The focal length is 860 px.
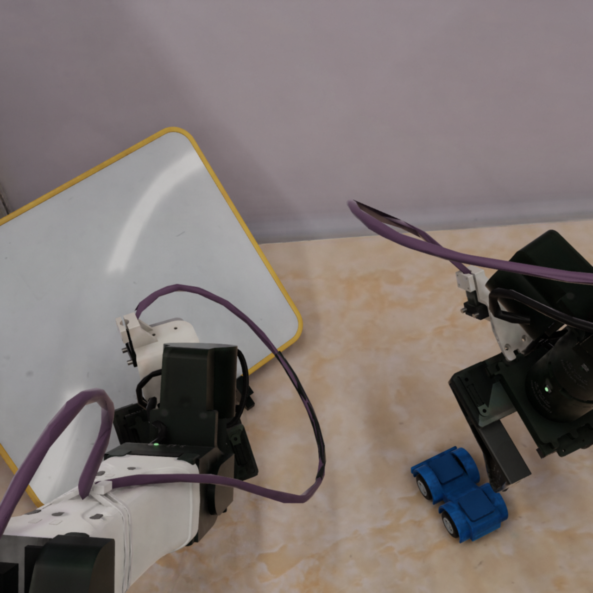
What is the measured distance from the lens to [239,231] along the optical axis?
97.0 centimetres

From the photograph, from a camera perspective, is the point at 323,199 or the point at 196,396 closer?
the point at 196,396

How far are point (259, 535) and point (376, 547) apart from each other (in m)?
0.116

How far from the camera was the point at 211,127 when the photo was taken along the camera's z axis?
3.493ft

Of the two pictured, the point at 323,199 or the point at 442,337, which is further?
the point at 323,199

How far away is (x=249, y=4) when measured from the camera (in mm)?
949

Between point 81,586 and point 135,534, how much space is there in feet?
0.362

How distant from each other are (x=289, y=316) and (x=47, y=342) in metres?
0.272

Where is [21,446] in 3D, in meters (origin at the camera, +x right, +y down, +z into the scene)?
(-0.274, 0.150, 0.853)

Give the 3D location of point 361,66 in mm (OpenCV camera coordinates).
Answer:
(76, -270, 1005)

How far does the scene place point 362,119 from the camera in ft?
3.468

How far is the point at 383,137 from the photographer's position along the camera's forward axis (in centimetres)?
107.6

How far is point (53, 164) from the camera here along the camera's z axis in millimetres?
1105

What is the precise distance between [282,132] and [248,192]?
105 mm

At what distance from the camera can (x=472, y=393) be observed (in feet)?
2.366

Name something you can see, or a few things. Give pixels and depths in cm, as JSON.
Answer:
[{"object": "blue toy", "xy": [442, 475], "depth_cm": 84.5}]

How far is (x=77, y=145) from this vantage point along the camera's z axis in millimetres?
1085
